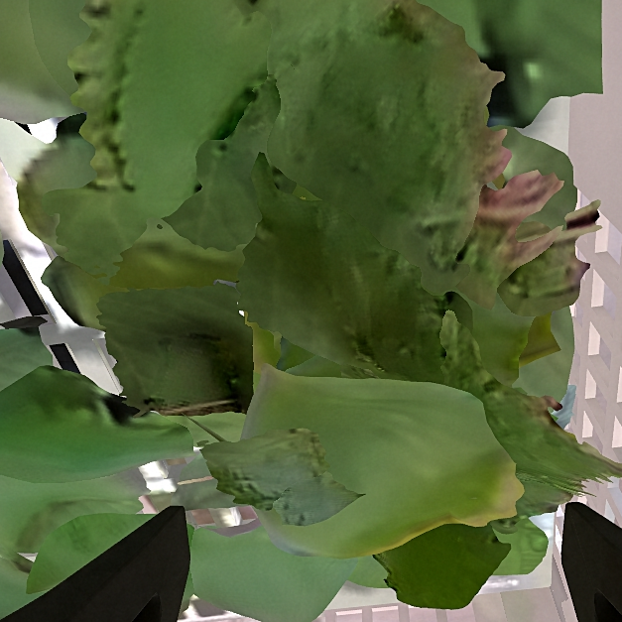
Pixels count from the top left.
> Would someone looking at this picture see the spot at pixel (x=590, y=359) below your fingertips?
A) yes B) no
B
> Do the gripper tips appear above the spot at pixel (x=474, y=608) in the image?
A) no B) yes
B
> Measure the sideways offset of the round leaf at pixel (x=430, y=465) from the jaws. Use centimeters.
Right by 1.2 cm
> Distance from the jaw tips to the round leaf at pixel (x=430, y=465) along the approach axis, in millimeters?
14 mm
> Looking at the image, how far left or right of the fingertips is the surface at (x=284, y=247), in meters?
Left by 0.018 m
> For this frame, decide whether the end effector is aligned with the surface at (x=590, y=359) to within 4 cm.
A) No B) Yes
A
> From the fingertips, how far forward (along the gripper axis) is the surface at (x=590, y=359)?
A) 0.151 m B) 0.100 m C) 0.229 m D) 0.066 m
D
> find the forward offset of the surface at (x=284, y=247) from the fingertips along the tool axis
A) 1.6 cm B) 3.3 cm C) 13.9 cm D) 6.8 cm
A
